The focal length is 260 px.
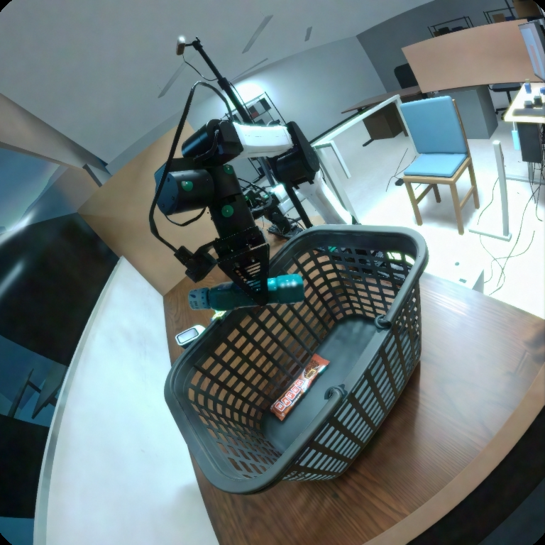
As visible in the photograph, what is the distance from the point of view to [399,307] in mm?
271

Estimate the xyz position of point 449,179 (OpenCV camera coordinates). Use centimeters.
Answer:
(112.2, -58.7, 130.9)

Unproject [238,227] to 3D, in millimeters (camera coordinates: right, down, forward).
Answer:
(-46, -62, 352)

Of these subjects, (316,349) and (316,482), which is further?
(316,349)

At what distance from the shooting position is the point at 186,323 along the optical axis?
1.141 metres

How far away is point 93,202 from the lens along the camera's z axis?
122.5 cm

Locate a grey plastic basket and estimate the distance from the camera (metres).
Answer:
(358, 374), 0.246 metres

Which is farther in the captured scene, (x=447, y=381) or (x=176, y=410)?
(x=447, y=381)

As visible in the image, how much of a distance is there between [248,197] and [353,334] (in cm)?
73.5

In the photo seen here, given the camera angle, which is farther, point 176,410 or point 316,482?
point 316,482

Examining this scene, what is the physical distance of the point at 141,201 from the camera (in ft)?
4.450

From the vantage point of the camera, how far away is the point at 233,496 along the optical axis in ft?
1.396

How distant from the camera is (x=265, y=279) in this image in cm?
34.5

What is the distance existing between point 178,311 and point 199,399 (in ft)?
2.128

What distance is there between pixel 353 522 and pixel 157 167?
168.3 cm

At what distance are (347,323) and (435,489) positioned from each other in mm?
432

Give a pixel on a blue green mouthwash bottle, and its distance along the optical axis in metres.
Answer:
(224,295), 0.357 metres

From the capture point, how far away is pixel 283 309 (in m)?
0.844

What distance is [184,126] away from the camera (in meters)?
1.290

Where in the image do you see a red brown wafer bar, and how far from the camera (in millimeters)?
[316,362], 566 millimeters
